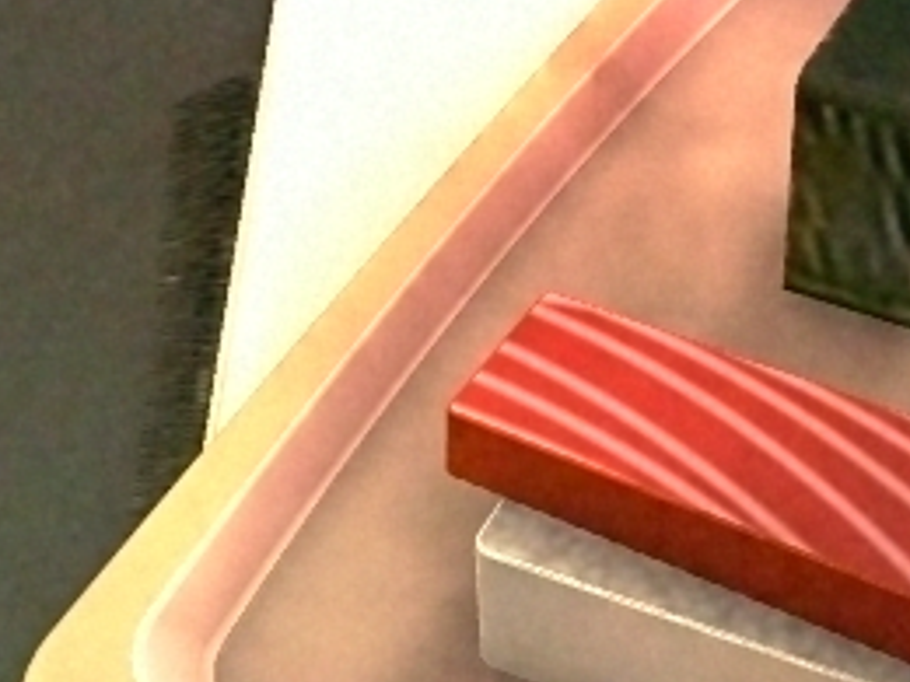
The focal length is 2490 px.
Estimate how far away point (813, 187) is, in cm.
32.6
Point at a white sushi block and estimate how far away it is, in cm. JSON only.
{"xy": [614, 627], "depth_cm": 27.6}
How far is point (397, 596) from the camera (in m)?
0.299
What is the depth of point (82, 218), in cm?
36.7
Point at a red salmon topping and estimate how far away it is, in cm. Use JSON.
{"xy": [582, 449], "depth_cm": 27.3}
